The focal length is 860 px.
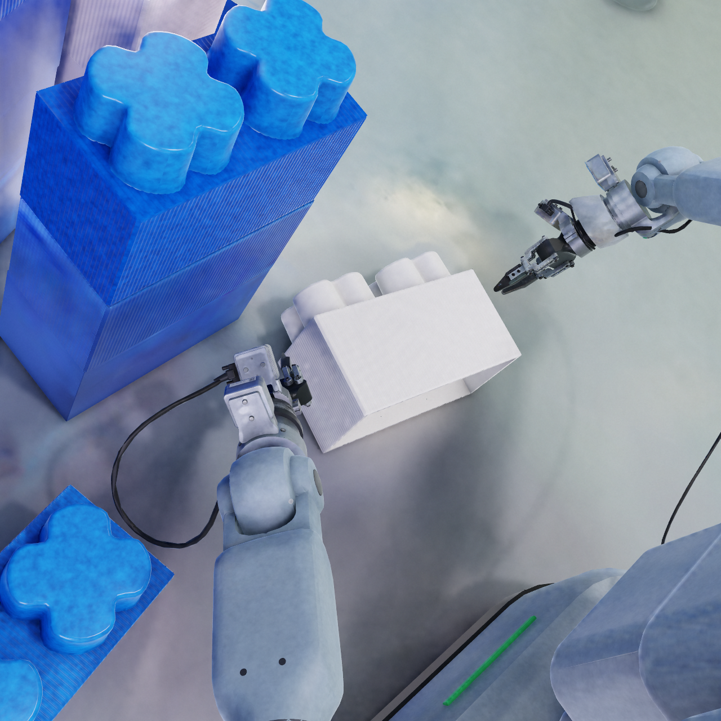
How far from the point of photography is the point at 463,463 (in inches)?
52.50

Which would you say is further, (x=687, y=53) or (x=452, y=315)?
(x=687, y=53)

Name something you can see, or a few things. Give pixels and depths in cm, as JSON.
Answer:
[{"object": "white block", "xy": [359, 389], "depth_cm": 113.2}, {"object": "blue block", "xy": [248, 114], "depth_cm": 81.8}]

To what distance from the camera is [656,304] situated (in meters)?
1.691

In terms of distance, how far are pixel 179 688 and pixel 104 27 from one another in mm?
751

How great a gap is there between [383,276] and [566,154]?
0.700m

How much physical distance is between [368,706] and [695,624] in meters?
0.663

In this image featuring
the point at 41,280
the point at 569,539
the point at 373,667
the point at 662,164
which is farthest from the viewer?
the point at 569,539

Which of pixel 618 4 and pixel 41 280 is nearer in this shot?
pixel 41 280

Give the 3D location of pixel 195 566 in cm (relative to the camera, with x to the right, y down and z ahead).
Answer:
(-20.9, 26.1, 109.2)

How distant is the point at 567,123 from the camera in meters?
1.825

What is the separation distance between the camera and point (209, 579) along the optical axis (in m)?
1.092

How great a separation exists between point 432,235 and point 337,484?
518 millimetres

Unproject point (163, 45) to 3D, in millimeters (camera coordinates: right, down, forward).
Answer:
(-172, -275, 751)

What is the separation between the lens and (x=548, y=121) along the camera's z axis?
179.9 cm

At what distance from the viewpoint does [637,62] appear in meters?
2.043

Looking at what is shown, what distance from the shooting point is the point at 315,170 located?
3.067ft

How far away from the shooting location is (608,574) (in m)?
1.051
